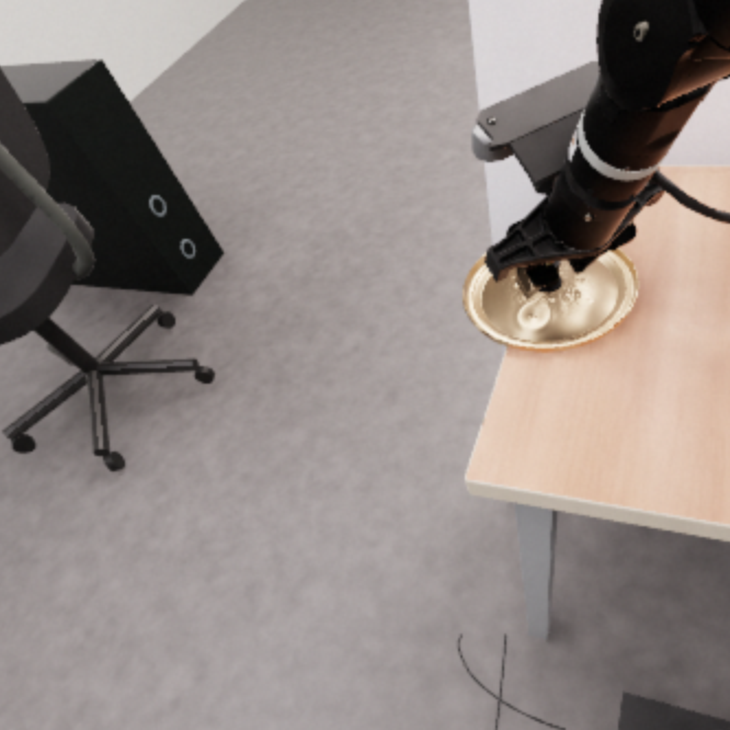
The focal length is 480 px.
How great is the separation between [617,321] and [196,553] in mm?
1203

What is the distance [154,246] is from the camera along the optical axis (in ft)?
6.377

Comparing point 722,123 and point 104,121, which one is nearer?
point 722,123

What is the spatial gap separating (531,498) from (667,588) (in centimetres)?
78.8

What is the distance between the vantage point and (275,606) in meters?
1.105

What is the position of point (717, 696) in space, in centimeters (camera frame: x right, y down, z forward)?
(66.3, 61.6, 67.3)

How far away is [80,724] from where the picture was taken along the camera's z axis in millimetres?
1062

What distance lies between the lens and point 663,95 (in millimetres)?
242

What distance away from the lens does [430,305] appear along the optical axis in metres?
1.661

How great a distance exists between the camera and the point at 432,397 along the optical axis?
54.83 inches

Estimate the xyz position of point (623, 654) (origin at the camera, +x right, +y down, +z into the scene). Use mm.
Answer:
(521, 579, 777)

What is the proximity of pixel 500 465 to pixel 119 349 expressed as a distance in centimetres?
165.4

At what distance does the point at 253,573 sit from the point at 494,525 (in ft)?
1.995

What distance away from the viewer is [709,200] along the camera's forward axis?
1.663 ft

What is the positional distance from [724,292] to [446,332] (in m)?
1.142

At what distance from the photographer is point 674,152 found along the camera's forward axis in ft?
1.827

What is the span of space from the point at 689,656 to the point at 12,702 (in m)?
1.517

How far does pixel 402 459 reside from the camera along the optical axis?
128.0 centimetres

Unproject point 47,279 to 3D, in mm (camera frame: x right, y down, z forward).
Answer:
(-687, -146, 1369)
